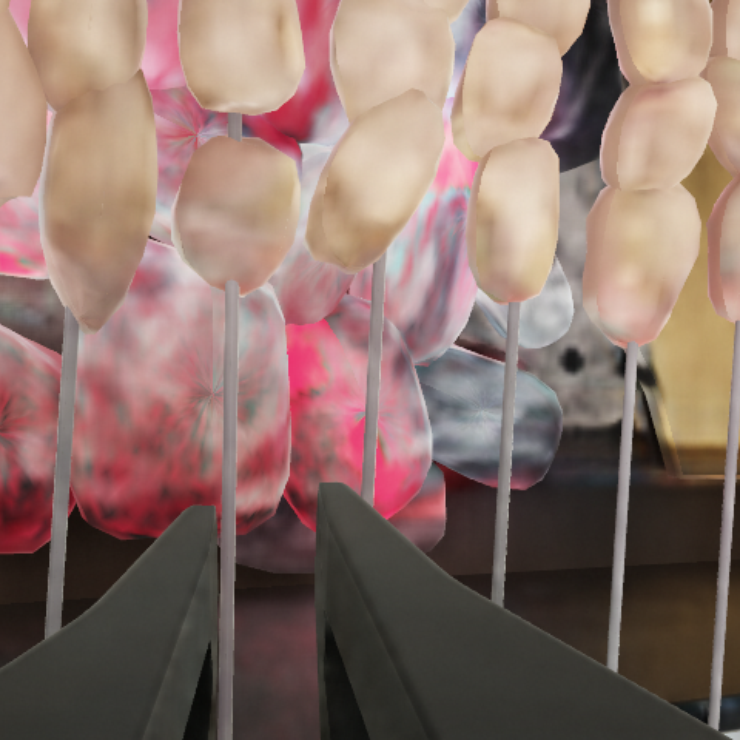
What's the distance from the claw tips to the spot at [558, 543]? The distance from the fingertips to the spot at [558, 543] is 19.7 cm.
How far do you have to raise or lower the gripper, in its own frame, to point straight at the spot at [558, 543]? The up/down move of the end effector in its own frame that lines it up with the spot at [558, 543] is 10.8 cm down.
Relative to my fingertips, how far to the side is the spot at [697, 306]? Measured left/right from the fingertips, the spot at [697, 306] sits 12.1 cm to the right.
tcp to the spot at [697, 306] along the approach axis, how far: The forward distance from the fingertips along the gripper's pointing direction to the spot at [697, 306] is 17.8 cm.
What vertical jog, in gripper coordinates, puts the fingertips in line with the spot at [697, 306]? The up/down move of the end effector in its own frame that lines it up with the spot at [697, 306] is 5.3 cm down.
